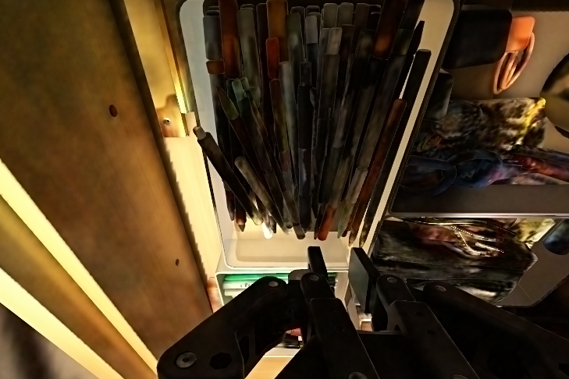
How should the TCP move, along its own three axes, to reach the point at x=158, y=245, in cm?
Move the gripper 14.8 centimetres to the left, 2.4 centimetres down and 8.0 centimetres forward.
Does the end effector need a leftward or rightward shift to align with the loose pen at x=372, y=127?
Hmm, right.
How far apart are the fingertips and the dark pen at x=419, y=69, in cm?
Approximately 12.7 centimetres.
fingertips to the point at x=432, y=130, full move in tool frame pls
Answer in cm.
In the end effector's own frame, reaching the point at x=432, y=130 takes a move of 9.5 centimetres to the right, 7.9 centimetres up and 8.9 centimetres forward.
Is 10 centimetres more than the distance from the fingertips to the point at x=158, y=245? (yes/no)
no
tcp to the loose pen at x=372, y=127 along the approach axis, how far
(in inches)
2.0 inches more.
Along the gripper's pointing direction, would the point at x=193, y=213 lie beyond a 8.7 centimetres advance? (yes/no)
yes
